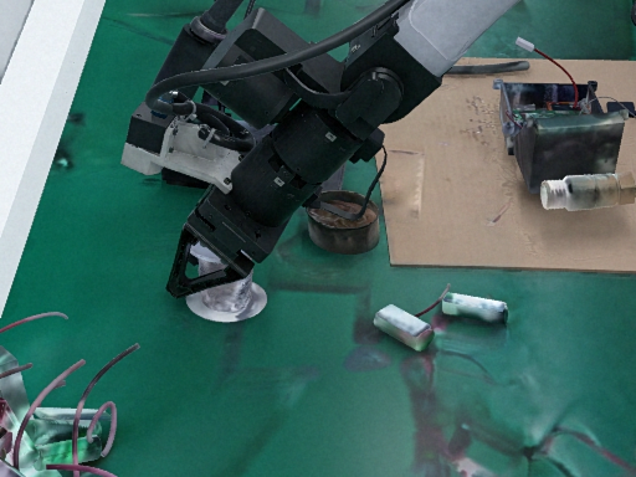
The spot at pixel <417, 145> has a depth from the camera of 1.72 meters.
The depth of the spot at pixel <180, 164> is 1.42 meters.
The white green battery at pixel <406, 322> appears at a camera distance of 1.45 meters.
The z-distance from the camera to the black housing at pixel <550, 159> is 1.62 meters.
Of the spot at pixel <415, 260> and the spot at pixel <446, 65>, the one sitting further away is the spot at pixel <415, 260>.
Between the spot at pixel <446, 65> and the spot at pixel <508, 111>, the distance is 0.39 meters.
